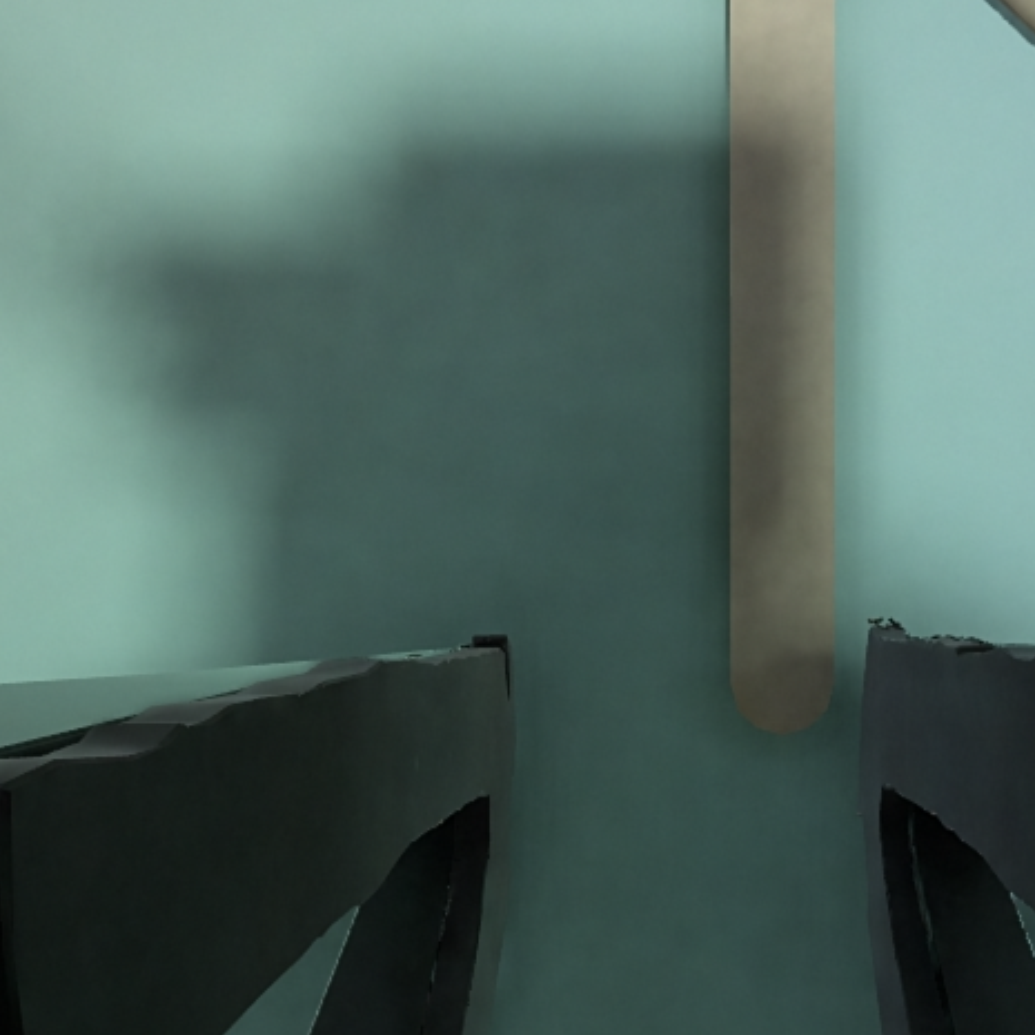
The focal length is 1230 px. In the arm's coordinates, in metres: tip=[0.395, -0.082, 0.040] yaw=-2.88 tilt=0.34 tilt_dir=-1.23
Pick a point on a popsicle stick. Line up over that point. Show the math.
Popsicle stick: pixel (766, 121)
Where the gripper would land: (693, 678)
Offset right in the image ≈ 0.008 m
Offset up in the image ≈ 0.052 m
Image right, in the arm's axes = (cos(yaw), sin(yaw)) = (cos(-2.88), sin(-2.88)) = (-0.966, -0.259)
Image up, in the arm's axes = (-sin(yaw), cos(yaw)) = (0.259, -0.966)
Move = offset right * image right + offset up * image up = 0.008 * (-0.966, -0.259) + 0.052 * (0.259, -0.966) = (0.006, -0.052) m
Target = tip + move = (0.395, -0.082) + (0.006, -0.052) = (0.401, -0.134) m
Length of the move = sqrt(0.006^2 + (-0.052)^2) = 0.052 m
Lined up before moving (within 0.02 m)? 0.052 >= 0.02, so no
